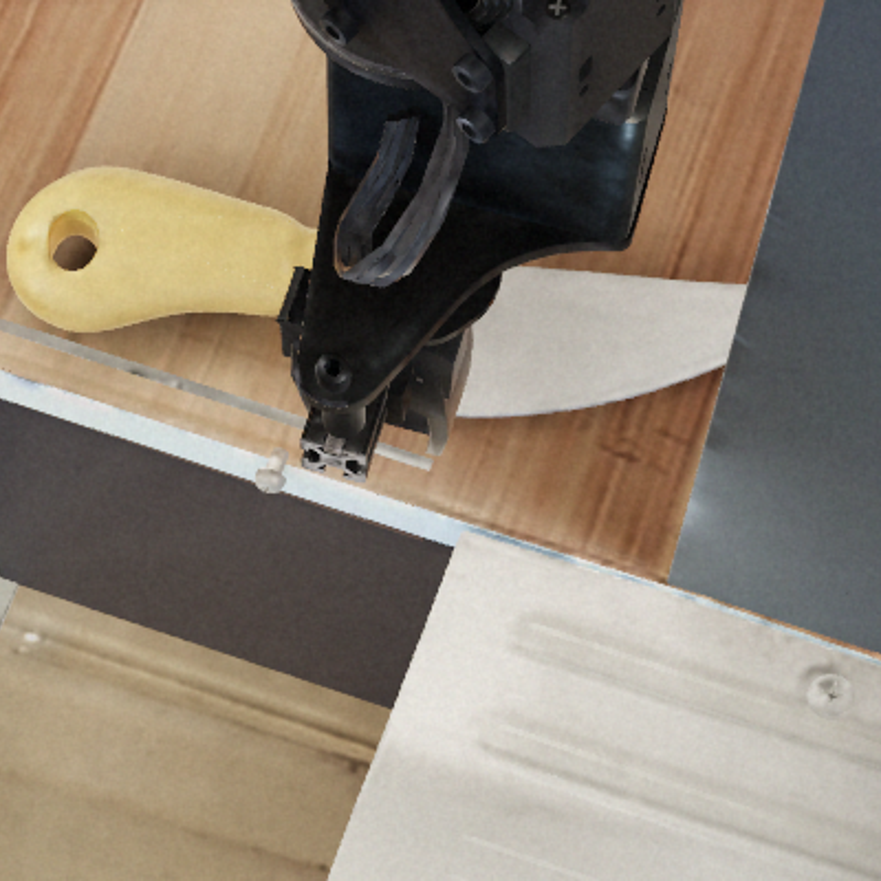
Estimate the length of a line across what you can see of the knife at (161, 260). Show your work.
Real span ~ 2.4 cm
Endpoints: (161, 176), (161, 316)
Apparent span = 316 - 176 = 140 px
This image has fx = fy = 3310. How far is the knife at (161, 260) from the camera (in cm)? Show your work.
Depth = focal length * real span / apparent span = 3310 * 2.4 / 140 = 56.7 cm
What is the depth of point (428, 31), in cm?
42.8
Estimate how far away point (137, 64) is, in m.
0.59
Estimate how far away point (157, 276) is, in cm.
56.2
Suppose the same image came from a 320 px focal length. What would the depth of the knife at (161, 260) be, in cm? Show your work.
Depth = focal length * real span / apparent span = 320 * 2.4 / 140 = 5.5 cm
